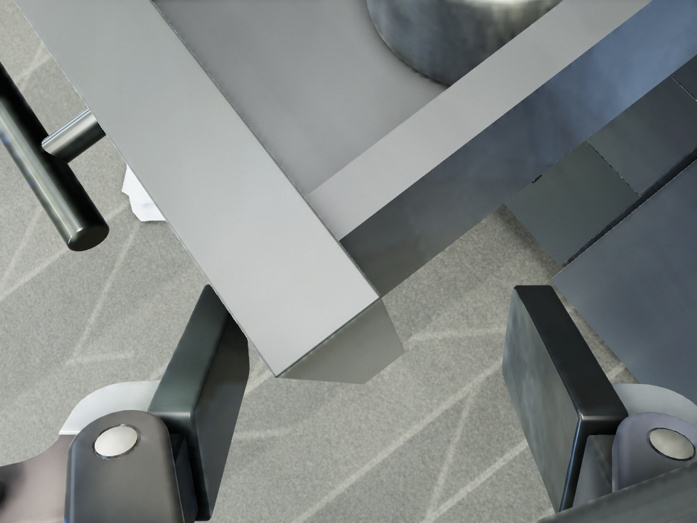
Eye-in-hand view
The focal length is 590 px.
- Give the depth of point (64, 103) relative to the camera. I need it in centimeters.
- approximately 105.5 centimeters
- So which is further, point (329, 56) or point (168, 368)?
- point (329, 56)
- Could you estimate how far point (323, 342) is from the camera, in centimeters?
- approximately 9.0 centimeters
- Find the distance between point (52, 477) and the camera. I need it in centimeters.
- approximately 7.2 centimeters
- how far point (52, 477) from point (83, 424)
I need it in centimeters.
- approximately 1.0 centimeters
- Estimate how far from the lens point (83, 424) is. I need it in centimeters.
- approximately 8.1 centimeters
